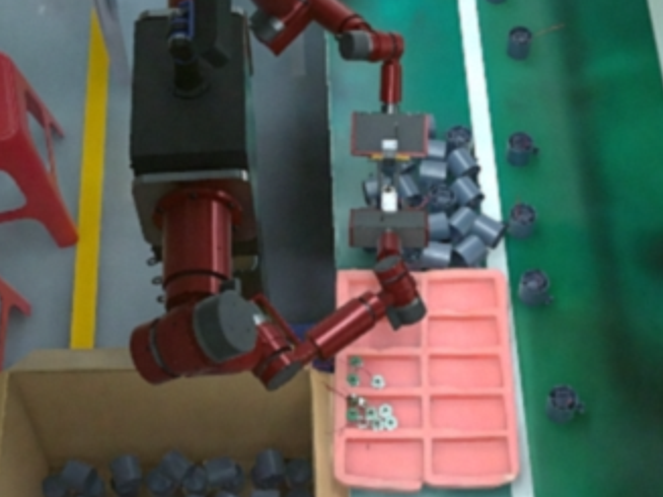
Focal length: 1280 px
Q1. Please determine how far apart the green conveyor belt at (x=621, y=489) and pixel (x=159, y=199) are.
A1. 0.97 metres

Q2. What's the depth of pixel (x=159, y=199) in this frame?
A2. 2.04 metres

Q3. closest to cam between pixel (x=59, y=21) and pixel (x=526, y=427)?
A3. Pixel (x=526, y=427)

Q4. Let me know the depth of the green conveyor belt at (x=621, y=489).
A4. 2.29 metres

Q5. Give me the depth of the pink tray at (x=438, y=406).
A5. 2.37 metres

